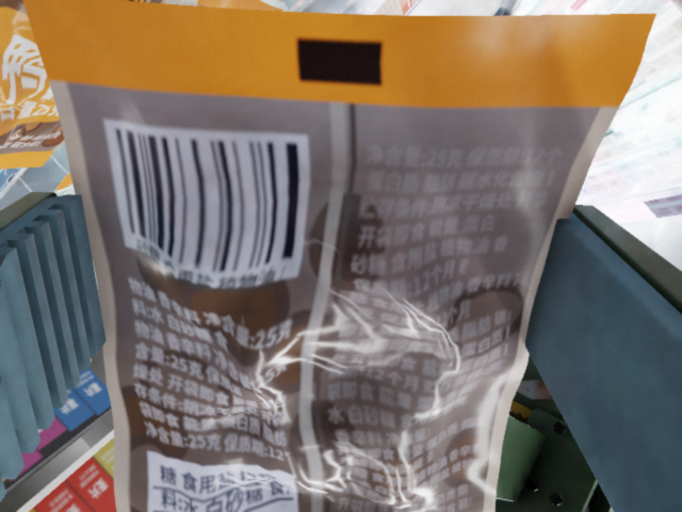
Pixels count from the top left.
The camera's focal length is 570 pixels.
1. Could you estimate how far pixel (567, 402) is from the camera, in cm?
Roughly 7.4 centimetres.
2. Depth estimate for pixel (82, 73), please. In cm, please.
Roughly 7.4 centimetres.
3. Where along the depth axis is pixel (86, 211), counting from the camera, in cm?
Roughly 8.3 centimetres.
